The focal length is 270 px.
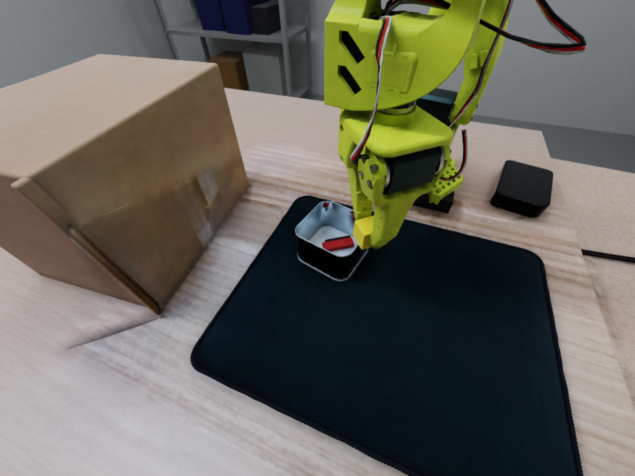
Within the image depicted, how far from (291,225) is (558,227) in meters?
0.323

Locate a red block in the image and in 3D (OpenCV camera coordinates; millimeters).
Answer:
(345,243), at (31, 6, 294)

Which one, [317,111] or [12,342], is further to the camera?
[317,111]

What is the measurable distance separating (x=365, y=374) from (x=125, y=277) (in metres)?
0.205

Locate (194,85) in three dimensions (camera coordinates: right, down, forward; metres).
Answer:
(-0.112, -0.139, 0.246)

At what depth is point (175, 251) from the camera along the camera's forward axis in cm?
26.5

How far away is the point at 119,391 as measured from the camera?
8.46 inches

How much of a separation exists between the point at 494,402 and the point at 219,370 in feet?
0.703

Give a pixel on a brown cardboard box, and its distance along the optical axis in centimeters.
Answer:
(135, 214), 21.3 centimeters

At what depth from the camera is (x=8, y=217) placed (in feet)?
0.626

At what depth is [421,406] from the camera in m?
0.201

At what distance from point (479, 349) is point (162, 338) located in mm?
277

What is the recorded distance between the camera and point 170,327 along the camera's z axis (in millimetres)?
249

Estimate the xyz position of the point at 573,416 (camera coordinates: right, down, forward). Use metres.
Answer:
(0.189, 0.132, 0.199)

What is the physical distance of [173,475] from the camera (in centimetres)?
18.1

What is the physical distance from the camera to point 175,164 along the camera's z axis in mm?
243

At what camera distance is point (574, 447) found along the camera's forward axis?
0.603 ft

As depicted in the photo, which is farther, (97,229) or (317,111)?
(317,111)
